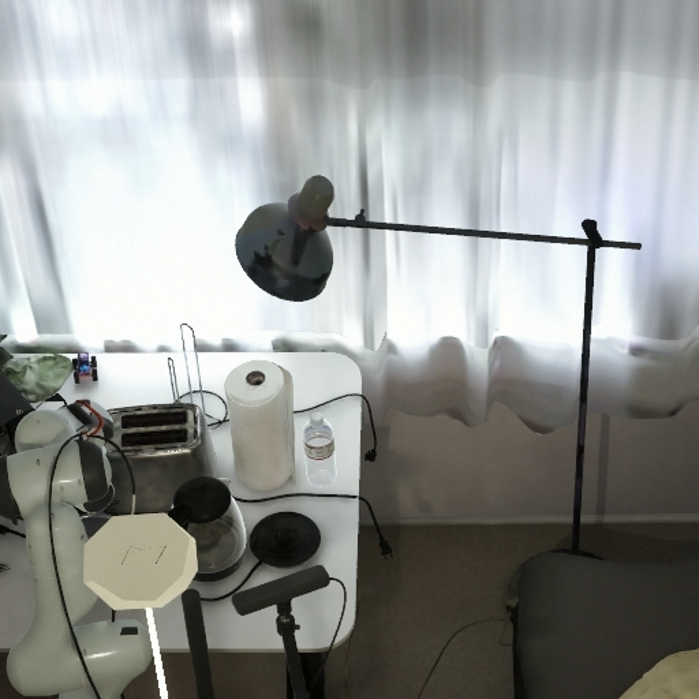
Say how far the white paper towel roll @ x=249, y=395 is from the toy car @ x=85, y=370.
0.5 metres
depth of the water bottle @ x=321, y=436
4.5 metres
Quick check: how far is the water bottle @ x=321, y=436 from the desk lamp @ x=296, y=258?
0.4 metres
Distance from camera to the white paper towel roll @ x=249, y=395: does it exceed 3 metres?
yes
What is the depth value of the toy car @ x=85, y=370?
4.8 metres
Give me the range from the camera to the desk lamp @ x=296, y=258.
4.2 metres
